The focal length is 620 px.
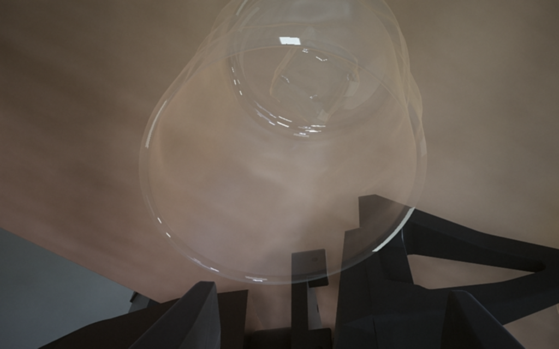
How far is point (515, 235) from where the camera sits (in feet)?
0.846

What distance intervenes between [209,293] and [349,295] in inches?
3.69

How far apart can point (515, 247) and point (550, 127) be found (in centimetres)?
5.0

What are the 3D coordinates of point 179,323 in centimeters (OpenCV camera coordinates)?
(-1.4, 2.1, 8.8)

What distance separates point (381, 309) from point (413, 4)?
10.5cm

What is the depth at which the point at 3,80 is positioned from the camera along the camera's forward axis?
0.242 m

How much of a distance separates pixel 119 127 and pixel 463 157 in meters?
0.138

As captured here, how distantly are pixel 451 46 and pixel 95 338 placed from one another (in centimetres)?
17.3

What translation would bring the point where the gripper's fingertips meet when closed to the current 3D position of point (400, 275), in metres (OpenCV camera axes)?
(0.031, 0.009, 0.094)

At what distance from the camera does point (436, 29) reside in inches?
8.51

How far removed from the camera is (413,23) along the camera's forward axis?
0.708ft

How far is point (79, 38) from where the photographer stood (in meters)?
0.230

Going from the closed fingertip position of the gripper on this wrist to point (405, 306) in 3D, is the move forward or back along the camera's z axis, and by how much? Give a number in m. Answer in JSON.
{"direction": "forward", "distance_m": 0.072}

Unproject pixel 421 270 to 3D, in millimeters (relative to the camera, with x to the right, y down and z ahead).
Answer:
(63, 42, 272)

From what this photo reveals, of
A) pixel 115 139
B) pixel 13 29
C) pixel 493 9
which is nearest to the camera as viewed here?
pixel 493 9

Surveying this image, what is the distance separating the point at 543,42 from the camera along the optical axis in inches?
8.46

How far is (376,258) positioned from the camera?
0.649ft

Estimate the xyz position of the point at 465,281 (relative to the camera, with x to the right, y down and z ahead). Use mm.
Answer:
(83, 48, 273)

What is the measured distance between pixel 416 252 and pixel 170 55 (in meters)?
0.117

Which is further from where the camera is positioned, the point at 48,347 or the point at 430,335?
the point at 48,347

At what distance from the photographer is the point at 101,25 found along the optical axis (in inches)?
8.93

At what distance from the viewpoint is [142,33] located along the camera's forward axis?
227mm

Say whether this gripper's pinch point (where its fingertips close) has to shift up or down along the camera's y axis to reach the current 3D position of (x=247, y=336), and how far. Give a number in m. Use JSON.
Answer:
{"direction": "down", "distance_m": 0.037}

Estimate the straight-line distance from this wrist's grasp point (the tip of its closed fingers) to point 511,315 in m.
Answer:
0.108

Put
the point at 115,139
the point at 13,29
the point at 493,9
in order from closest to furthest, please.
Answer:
the point at 493,9 < the point at 13,29 < the point at 115,139

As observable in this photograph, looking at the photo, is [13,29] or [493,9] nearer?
[493,9]

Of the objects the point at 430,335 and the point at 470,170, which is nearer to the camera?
the point at 430,335
